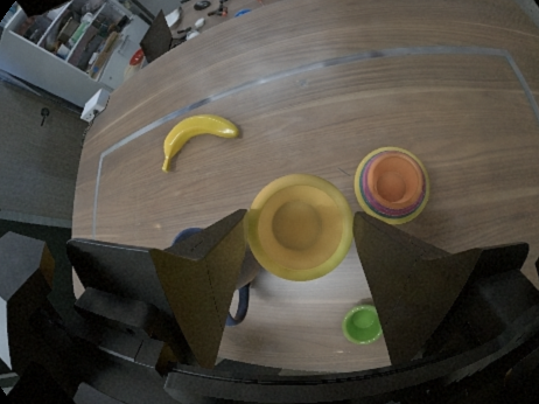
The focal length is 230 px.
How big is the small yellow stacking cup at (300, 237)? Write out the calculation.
True size ~ 5.3 cm
Edges: (300, 173), (300, 281)
Apparent size = 281 - 173 = 108 px
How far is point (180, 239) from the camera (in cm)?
24.8
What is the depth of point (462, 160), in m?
0.235
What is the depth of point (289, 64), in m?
0.350
